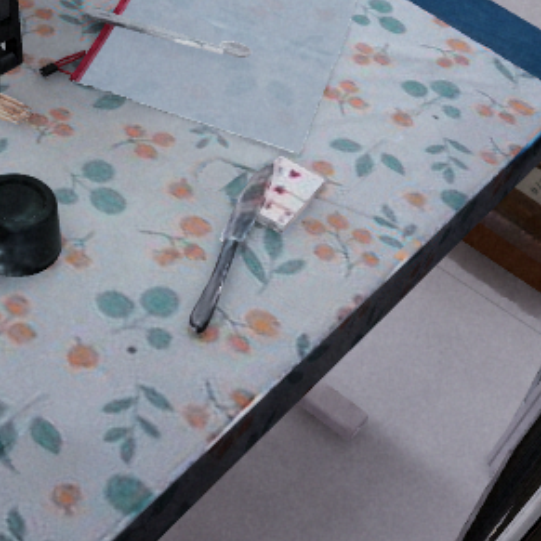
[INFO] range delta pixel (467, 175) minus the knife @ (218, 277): 18.6 cm
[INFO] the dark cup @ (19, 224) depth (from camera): 76.9 cm
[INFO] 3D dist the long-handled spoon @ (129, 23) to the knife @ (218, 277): 36.0 cm
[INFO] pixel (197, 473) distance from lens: 73.8 cm
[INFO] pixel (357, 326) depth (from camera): 89.3 cm
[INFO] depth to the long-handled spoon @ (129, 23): 104.7 cm
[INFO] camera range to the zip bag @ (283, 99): 103.0 cm
